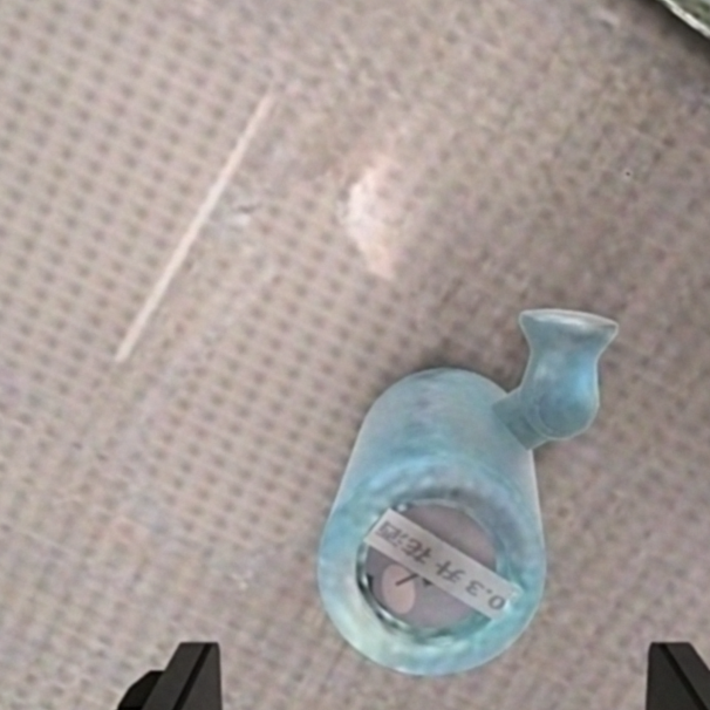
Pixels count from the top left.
The distance between the lens and the spot at <371, 559> is 196 mm.
The camera depth at the spot at <411, 504> is 192 mm.
The light blue watering can at <427, 465> appears at a camera distance of 187 mm.
In the depth comparison of the spot at <530, 554> and the spot at <565, 425>, the closer one is the spot at <530, 554>.
Measured from the camera, the spot at <538, 519> is 196 mm away.
